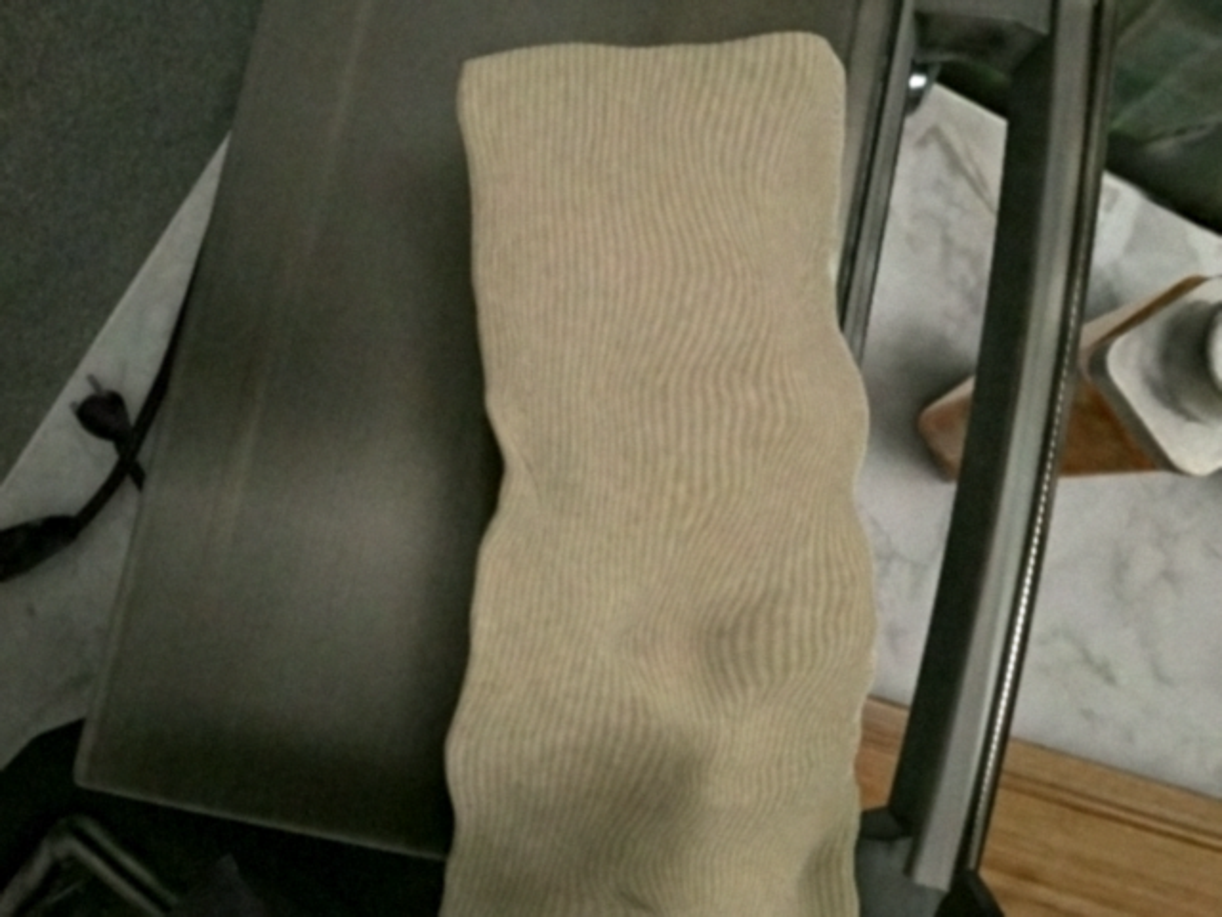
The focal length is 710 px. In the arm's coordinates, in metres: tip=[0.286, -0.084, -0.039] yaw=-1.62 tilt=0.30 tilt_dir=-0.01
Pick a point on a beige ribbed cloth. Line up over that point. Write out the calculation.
Beige ribbed cloth: pixel (751, 656)
Where the gripper would land: (602, 753)
Error right in the image ≈ 0.033 m
Error up in the image ≈ 0.019 m
Image right, in the arm's axes = (cos(yaw), sin(yaw)) = (cos(-1.62), sin(-1.62)) = (-0.049, -0.999)
Image up, in the arm's axes = (-sin(yaw), cos(yaw)) = (0.999, -0.049)
Move = error right × image right + error up × image up = 0.033 × (-0.049, -0.999) + 0.019 × (0.999, -0.049) = (0.017, -0.034) m
New position = tip + move = (0.286, -0.084) + (0.017, -0.034) = (0.303, -0.118) m
Distance to move = √(0.017² + (-0.034)²) = 0.038 m
Lined up before the move (within 0.02 m)? 0.038 ≥ 0.02, so no
